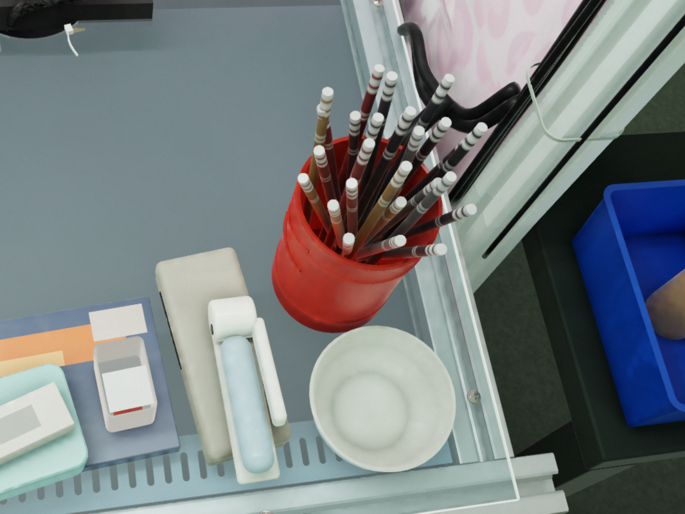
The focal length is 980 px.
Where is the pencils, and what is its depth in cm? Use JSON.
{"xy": [362, 165], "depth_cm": 51.4}
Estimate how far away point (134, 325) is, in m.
0.63
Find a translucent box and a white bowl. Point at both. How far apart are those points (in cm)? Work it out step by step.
Translucent box: pixel (124, 366), depth ~ 61.3 cm
White bowl: pixel (386, 413), depth ~ 64.2 cm
Gap across the image ~ 17.0 cm
Depth gap = 64.2 - 61.3 = 2.9 cm
Straight-line distance = sqrt(gap across the image**2 + depth gap**2) = sqrt(17.0**2 + 2.9**2) = 17.2 cm
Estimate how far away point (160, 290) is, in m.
0.64
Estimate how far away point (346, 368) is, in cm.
64.3
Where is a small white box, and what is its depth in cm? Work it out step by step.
Position in the image: (28, 432)
Opposite edges: (5, 403), (27, 451)
Apparent size = sqrt((27 - 5)**2 + (451 - 403)**2) = 53 px
True size ~ 3.0 cm
Depth = focal length * true size / apparent size = 980 * 3.0 / 53 = 55.5 cm
